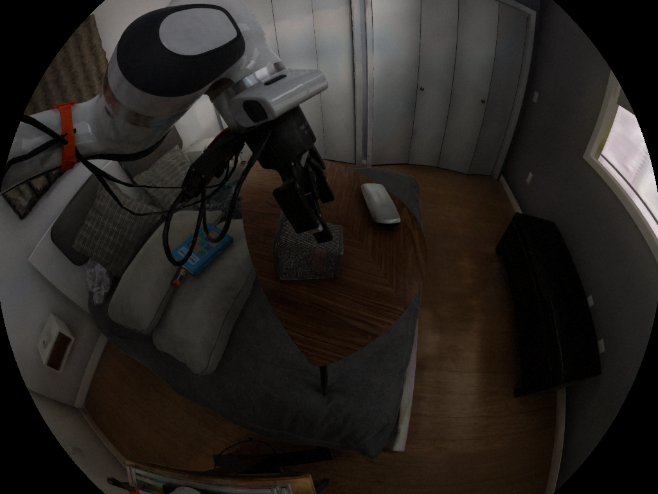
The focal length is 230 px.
Which of the two, the grey mesh penholder at (278, 267) or the glasses case at (382, 209), is further from the camera? -> the glasses case
Which sits in front relative to the camera, the surface at (92, 213) or the surface at (358, 417)? -> the surface at (358, 417)
I want the one farther from the camera, the surface at (557, 269) or the surface at (258, 237). -> the surface at (557, 269)
